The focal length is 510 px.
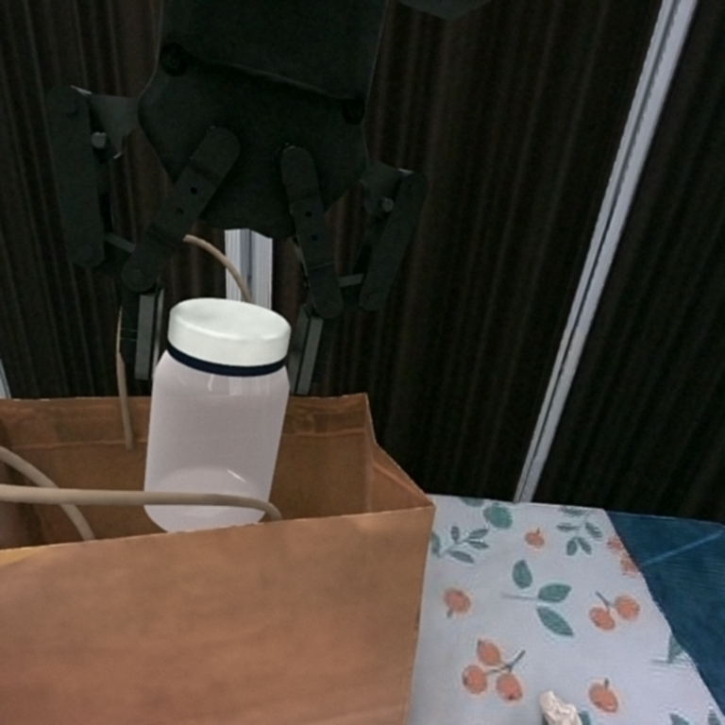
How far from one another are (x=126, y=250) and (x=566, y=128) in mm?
678

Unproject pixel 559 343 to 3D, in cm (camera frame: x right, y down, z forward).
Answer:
(33.6, -3.3, 86.5)

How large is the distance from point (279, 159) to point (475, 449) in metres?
0.81

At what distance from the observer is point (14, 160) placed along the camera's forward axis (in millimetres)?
698

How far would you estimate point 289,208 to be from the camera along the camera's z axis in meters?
0.20

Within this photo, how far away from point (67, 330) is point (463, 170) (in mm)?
646

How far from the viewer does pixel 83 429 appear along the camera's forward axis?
280 mm

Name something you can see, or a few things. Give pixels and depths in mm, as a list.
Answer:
- white jar (209,421): 206 mm

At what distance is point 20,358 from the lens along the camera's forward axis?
863 mm

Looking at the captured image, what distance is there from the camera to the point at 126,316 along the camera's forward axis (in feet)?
0.66

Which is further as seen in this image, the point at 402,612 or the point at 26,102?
the point at 26,102

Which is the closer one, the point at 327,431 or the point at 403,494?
the point at 403,494

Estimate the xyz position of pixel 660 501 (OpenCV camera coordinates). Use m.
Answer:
(0.486, 0.227, 0.828)

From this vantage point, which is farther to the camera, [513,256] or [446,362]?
[446,362]

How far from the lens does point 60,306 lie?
782 millimetres

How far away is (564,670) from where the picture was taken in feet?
1.41

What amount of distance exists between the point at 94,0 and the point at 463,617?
75.9cm

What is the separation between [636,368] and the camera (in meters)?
0.80
